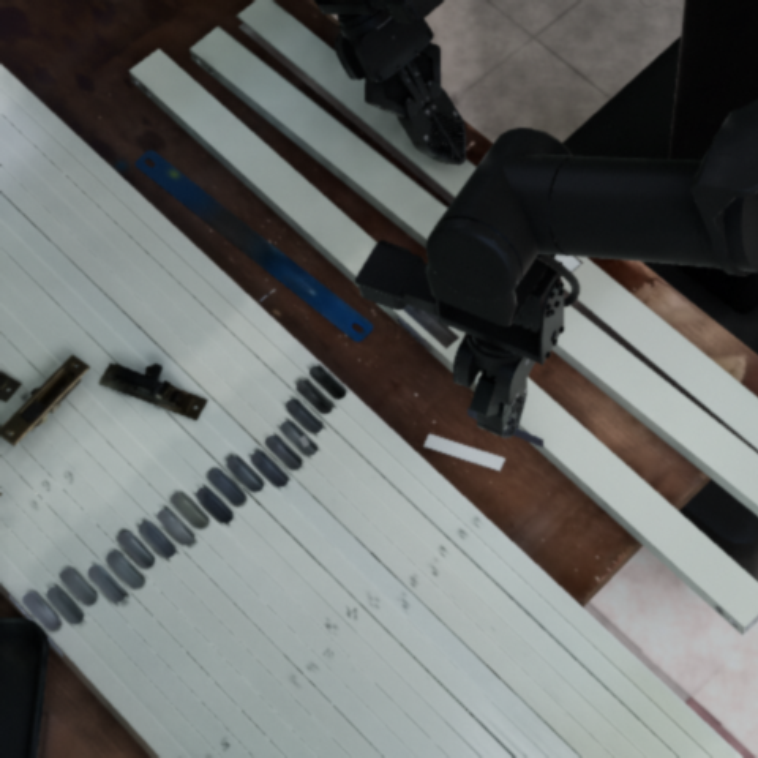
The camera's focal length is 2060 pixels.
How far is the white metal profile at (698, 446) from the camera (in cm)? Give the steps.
Real size ≈ 4.4 cm
Endpoints: (688, 460), (718, 423)
Size in the image = √((718 - 688)² + (460 - 423)²) = 48 px
Distance = focal length · real size / size in the image = 2060 · 4.4 / 48 = 188.8 cm
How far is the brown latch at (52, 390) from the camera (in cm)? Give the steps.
Real size ≈ 10.1 cm
Endpoints: (6, 442), (80, 360)
Size in the image = √((80 - 6)² + (442 - 360)²) = 110 px
Distance = focal length · real size / size in the image = 2060 · 10.1 / 110 = 189.1 cm
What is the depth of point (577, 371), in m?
1.936
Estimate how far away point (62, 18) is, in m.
2.145
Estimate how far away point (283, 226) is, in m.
2.018
